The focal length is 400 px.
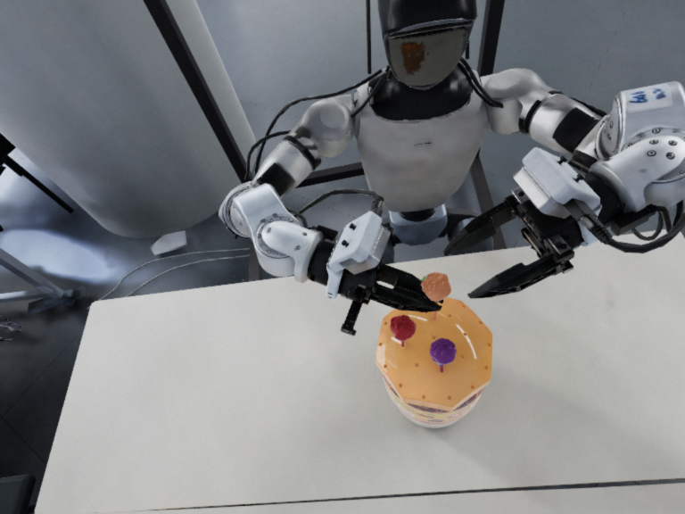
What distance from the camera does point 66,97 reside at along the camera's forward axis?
1394 mm

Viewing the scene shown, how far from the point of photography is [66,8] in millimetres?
1223

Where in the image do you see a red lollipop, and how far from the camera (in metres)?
(405, 327), 0.439 metres

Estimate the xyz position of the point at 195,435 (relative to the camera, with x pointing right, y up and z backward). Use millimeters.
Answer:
(-255, -311, -700)

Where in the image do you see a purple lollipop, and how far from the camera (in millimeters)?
[444, 350], 417 millimeters

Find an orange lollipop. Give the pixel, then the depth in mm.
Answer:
(432, 285), 381 mm

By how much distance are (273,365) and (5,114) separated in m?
1.46

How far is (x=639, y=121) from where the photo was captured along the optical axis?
1.101ft

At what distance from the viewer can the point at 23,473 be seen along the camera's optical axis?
1520 millimetres

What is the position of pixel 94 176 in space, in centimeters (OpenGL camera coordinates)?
(-103.6, 33.8, -168.5)

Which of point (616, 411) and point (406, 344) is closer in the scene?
point (406, 344)

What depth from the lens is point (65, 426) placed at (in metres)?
0.75

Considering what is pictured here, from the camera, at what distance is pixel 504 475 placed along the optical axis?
0.60m

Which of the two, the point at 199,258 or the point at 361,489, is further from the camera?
the point at 199,258

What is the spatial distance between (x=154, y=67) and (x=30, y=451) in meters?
1.55

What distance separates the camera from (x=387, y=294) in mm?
415

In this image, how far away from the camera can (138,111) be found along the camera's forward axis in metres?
1.54

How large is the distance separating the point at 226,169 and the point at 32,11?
931 millimetres

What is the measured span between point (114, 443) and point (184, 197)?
4.541ft

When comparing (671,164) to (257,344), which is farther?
(257,344)
